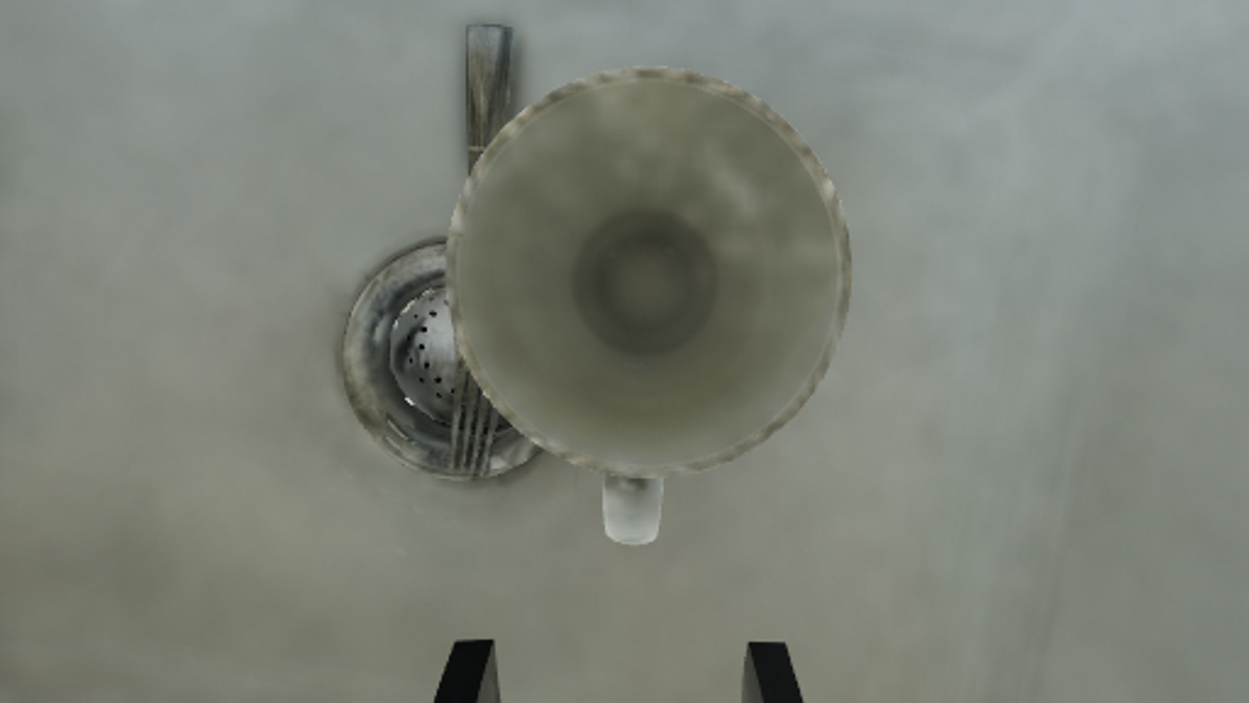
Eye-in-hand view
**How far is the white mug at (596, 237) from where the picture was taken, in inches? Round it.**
11

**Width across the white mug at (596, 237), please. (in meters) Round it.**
0.09

